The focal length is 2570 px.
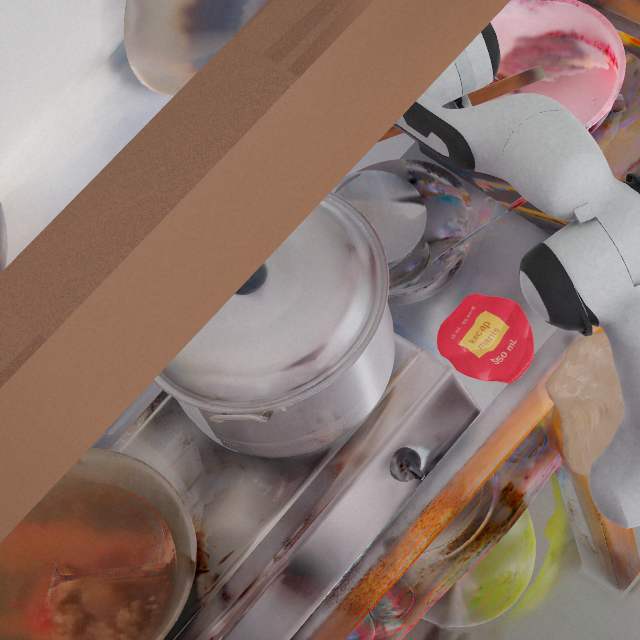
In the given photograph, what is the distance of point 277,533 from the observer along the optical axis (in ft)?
11.49

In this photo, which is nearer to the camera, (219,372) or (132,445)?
(219,372)

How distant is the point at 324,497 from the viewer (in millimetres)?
3515

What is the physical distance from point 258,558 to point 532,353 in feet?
1.68

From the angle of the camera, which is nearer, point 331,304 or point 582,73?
point 331,304

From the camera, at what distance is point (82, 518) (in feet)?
11.57

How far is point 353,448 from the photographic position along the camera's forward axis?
3.55 m

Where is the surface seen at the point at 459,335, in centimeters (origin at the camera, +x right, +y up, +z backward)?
(20.1, -2.2, -371.5)

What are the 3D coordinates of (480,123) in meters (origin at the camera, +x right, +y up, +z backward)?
(0.190, 0.233, -3.054)

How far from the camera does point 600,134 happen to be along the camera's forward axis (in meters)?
3.74

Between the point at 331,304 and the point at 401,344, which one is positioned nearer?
the point at 331,304

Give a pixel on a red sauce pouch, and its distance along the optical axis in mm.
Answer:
[493, 344], 3695 mm

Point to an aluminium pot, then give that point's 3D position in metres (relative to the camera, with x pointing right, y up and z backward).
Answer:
(368, 375), at (0.065, -0.074, -3.444)

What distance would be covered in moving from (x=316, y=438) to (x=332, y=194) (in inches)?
13.07

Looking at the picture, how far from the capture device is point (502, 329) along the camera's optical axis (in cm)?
370.5

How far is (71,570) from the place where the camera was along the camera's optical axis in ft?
11.44

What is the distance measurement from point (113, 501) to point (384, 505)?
0.37 meters

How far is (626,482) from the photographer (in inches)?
122.81

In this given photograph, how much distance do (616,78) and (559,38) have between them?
12.9cm
